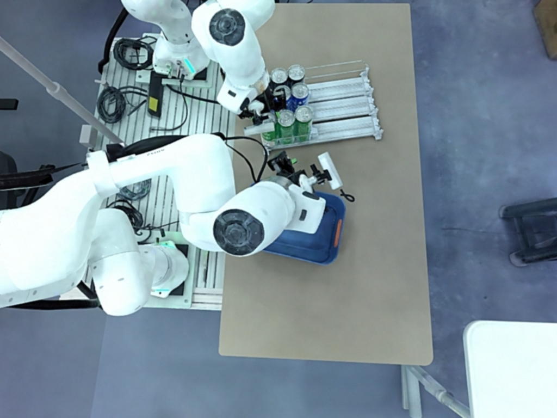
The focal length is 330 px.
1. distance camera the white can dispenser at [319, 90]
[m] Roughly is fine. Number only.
1.10
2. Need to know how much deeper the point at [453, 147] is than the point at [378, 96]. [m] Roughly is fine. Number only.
0.88
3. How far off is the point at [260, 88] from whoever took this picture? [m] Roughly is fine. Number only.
0.74
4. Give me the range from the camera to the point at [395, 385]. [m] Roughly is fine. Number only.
1.70
